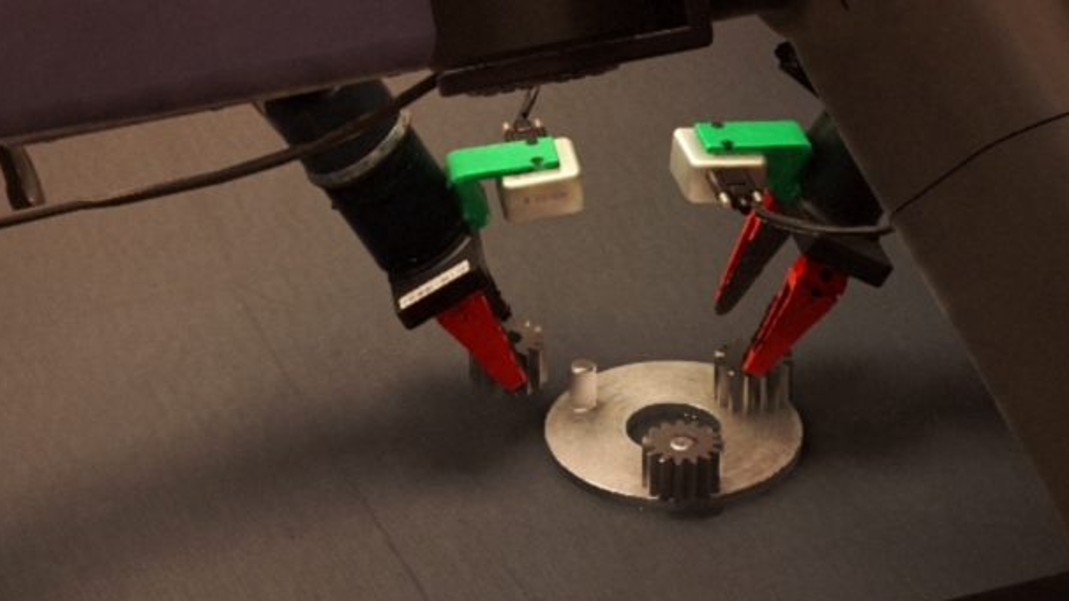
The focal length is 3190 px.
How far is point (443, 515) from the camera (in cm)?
166.0
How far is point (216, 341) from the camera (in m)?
1.816
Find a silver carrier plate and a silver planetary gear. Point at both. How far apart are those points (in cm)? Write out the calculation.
Silver carrier plate: at (752, 460), depth: about 167.9 cm
Silver planetary gear: at (680, 471), depth: about 163.5 cm
Difference across the image: about 4.2 cm
Depth difference = 167.9 - 163.5 = 4.4 cm
Distance = sqrt(difference across the image^2 + depth difference^2) = sqrt(4.2^2 + 4.4^2) = 6.1 cm
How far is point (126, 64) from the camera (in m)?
1.269
